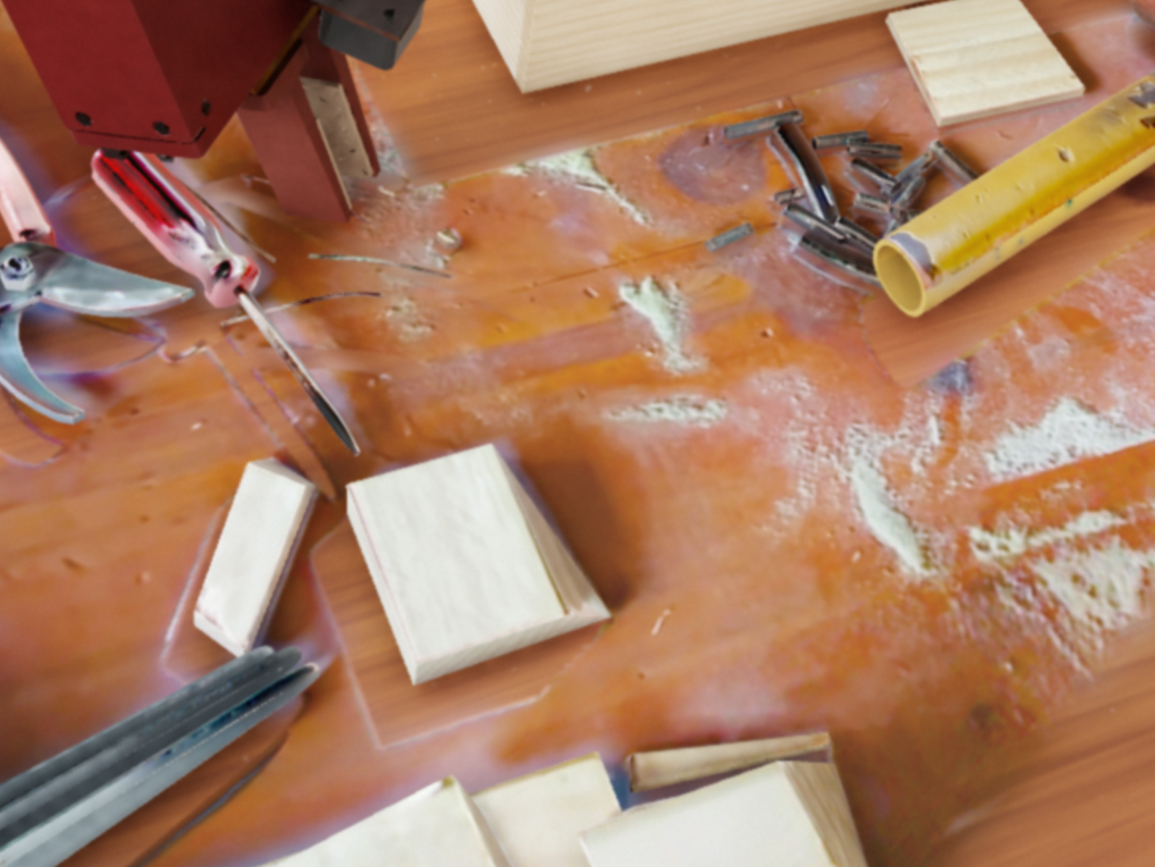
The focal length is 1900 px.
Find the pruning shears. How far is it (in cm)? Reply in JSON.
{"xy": [38, 267], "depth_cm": 57.7}
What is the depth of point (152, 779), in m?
0.49
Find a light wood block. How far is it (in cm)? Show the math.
Pixel: (465, 576)
Edge pixels: (441, 458), (510, 651)
Size in pixels = √((510 − 441)² + (651 − 458)²) = 205 px
Physical size ≈ 6.0 cm
Depth = focal length × physical size ÷ size in pixels = 1900 × 6.0 ÷ 205 = 55.6 cm
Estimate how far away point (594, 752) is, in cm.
50.3
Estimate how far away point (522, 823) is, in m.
0.49
